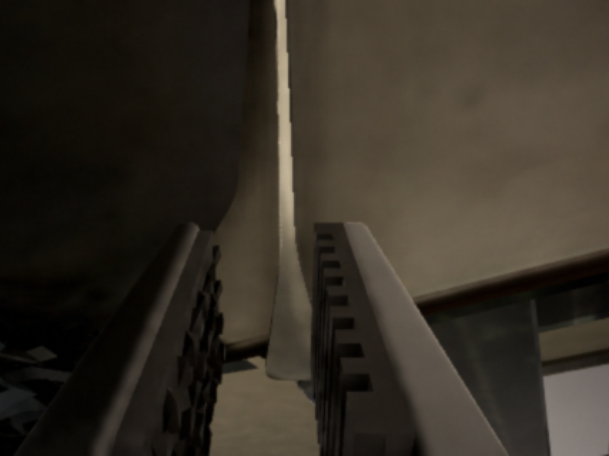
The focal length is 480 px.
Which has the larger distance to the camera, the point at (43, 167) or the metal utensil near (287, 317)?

the metal utensil near (287, 317)

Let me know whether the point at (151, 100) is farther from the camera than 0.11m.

no

